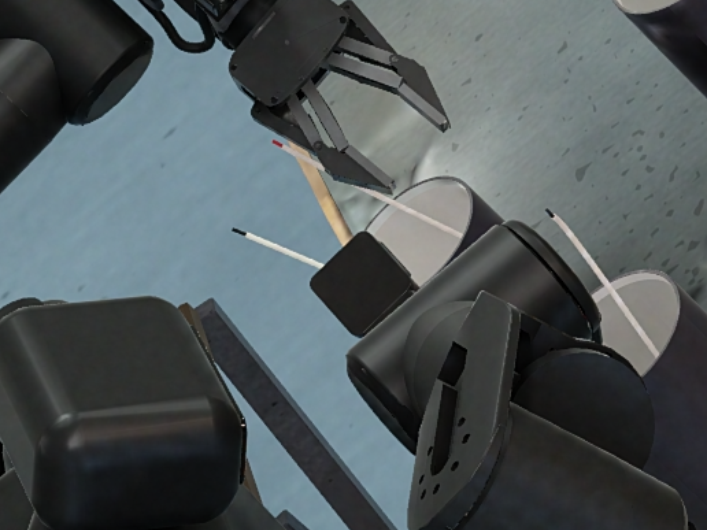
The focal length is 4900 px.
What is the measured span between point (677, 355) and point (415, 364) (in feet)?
1.424

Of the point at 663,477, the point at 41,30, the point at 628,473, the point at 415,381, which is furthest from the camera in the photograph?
the point at 41,30

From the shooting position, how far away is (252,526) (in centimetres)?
272.6

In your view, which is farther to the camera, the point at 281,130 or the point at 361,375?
the point at 281,130

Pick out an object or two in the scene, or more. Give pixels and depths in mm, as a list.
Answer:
- metal stool (261, 390): 4218 mm

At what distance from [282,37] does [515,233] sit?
2.013 feet

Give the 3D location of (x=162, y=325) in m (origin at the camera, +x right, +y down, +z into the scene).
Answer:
(-0.103, 0.032, 2.641)

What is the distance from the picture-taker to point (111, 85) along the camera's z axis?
3.161 m

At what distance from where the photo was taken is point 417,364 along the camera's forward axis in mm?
2507

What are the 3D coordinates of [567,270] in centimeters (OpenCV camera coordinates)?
(11.2, 0.3, 254.8)

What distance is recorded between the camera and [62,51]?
10.337ft

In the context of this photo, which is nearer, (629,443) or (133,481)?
(629,443)

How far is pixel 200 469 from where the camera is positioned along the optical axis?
257.5cm

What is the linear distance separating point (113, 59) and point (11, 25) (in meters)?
0.071

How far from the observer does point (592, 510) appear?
2297mm

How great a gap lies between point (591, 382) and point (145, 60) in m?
0.869

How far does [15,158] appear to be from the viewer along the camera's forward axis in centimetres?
316.4

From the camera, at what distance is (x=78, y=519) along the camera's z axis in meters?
2.568
